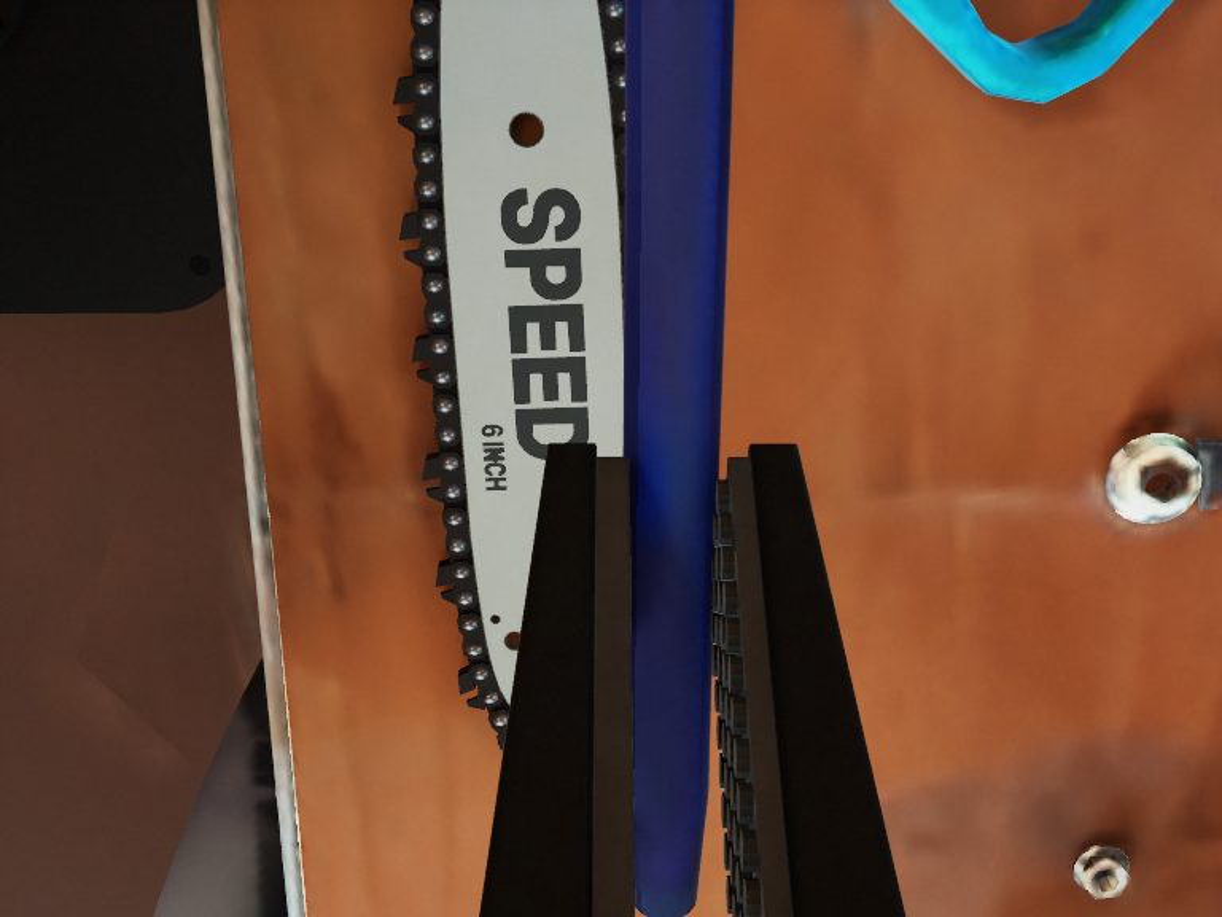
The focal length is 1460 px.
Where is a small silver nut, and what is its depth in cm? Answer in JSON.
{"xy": [1105, 868], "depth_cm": 33.0}
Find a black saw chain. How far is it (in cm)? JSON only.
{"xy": [471, 677], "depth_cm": 31.3}
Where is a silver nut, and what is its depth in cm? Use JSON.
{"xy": [1178, 462], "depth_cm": 29.1}
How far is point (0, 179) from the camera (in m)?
0.866
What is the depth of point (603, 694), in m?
0.117
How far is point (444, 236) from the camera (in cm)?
27.5
